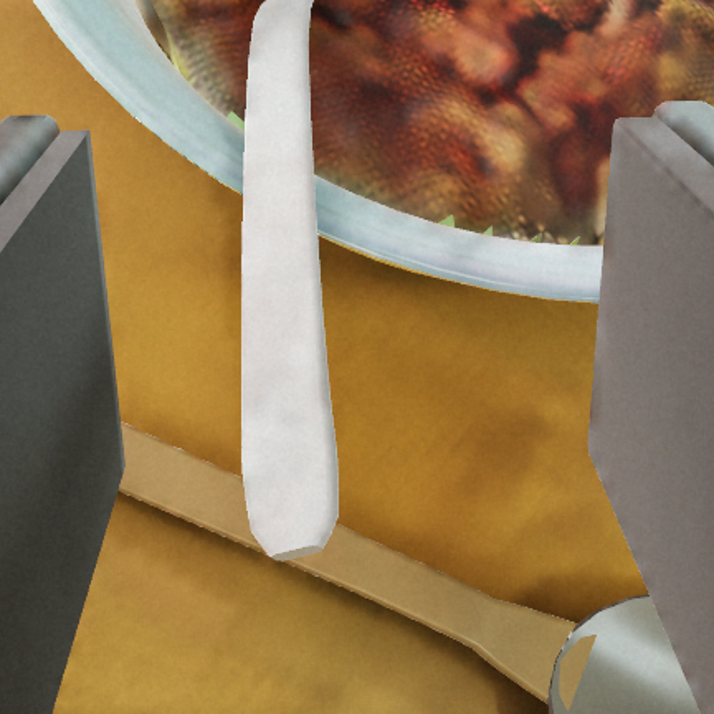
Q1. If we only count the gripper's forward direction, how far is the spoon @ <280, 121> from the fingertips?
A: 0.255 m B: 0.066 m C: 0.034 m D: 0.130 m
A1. B

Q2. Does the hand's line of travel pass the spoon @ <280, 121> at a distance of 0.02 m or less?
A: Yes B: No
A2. A

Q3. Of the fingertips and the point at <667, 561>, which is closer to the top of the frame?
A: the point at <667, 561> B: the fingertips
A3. B

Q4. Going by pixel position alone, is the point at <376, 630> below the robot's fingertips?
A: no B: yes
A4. B

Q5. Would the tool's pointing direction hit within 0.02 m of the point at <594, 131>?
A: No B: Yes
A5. A

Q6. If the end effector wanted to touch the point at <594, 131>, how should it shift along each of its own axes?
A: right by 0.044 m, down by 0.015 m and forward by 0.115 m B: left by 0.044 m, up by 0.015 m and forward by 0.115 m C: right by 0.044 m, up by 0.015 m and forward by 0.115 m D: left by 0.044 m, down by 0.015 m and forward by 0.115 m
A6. A

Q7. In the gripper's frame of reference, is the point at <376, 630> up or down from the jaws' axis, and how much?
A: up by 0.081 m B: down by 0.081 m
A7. B

